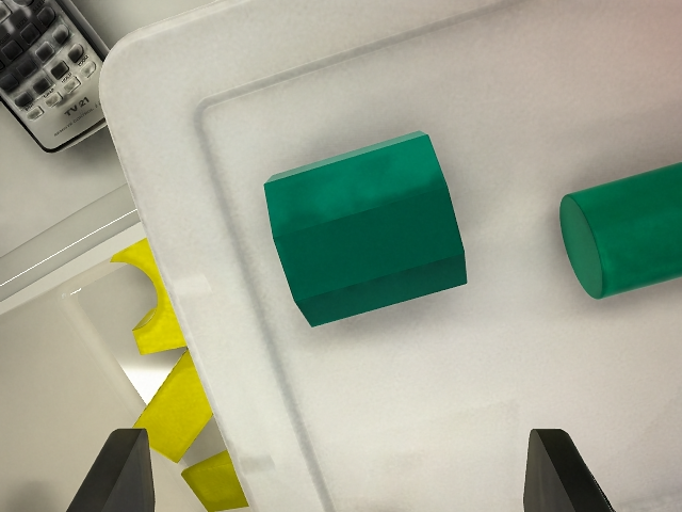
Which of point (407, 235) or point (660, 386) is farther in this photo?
point (660, 386)

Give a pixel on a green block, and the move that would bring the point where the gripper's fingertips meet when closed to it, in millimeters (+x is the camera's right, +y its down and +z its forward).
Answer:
[398,239], offset (12, -44, 5)

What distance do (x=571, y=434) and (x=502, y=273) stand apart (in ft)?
0.187

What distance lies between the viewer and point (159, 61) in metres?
0.165

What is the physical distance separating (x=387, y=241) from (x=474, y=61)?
0.061 m

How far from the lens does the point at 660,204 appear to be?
0.487 feet

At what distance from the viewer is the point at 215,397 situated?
0.623 ft

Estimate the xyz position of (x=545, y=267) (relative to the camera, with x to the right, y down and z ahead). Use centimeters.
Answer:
(5.8, 0.3, 18.0)

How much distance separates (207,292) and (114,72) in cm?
6.5

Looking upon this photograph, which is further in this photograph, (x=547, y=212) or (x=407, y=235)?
(x=547, y=212)

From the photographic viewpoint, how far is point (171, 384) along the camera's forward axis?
30.9cm

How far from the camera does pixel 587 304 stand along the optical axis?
18.3cm

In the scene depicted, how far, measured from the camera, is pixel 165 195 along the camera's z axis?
17.4cm

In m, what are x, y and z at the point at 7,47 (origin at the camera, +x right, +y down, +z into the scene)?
(-0.142, -0.089, 0.268)

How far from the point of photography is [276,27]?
0.533 feet

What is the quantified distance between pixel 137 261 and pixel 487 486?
0.575 feet

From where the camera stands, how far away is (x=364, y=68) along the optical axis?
167 millimetres

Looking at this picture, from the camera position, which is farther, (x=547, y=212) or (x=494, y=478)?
(x=494, y=478)
